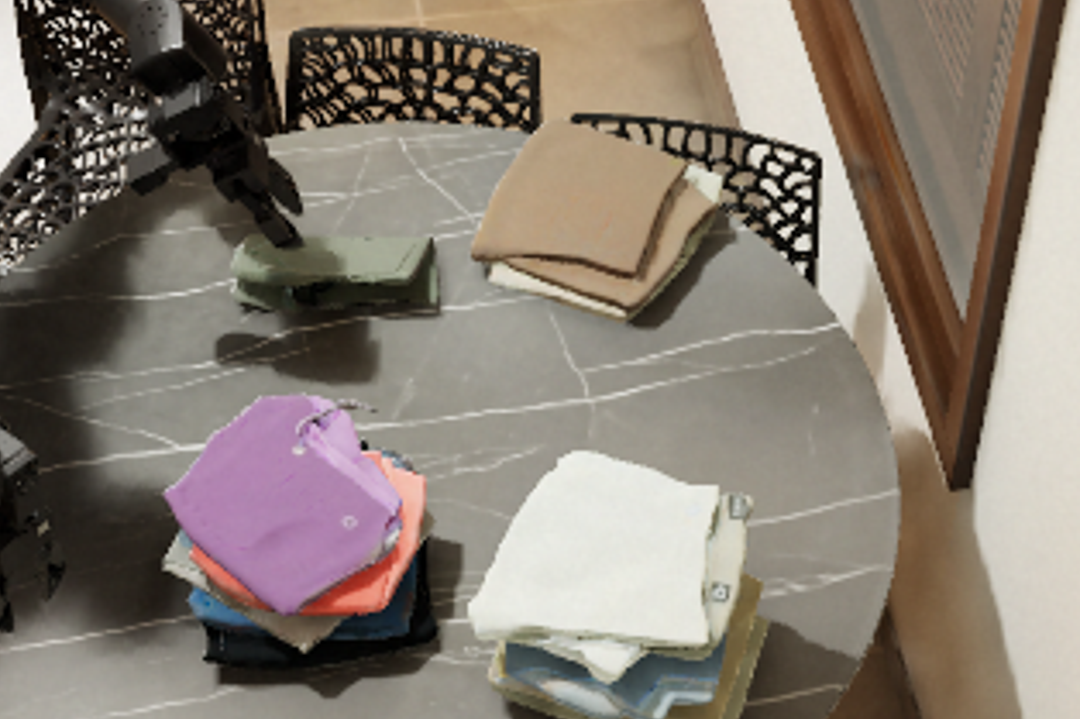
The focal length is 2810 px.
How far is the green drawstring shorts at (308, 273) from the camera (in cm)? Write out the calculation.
True span: about 26.6 cm
Endpoints: (234, 273), (435, 273)
Span in the image = 435 - 234 = 201 px
Depth = focal length * true span / span in the image = 2810 * 26.6 / 201 = 371.9 cm
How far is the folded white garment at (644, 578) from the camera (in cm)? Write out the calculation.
True span: about 28.9 cm
Endpoints: (507, 533), (734, 608)
Span in the image = sqrt((734 - 507)^2 + (608 - 533)^2) = 239 px
Depth = focal length * true span / span in the image = 2810 * 28.9 / 239 = 339.8 cm
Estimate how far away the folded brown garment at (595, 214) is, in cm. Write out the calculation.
True span: about 26.8 cm
Endpoints: (499, 181), (683, 245)
Span in the image = sqrt((683 - 499)^2 + (245 - 181)^2) = 195 px
Depth = focal length * true span / span in the image = 2810 * 26.8 / 195 = 386.2 cm
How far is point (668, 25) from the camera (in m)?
5.193
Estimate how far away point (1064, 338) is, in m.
3.202
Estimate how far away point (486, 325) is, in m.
3.684
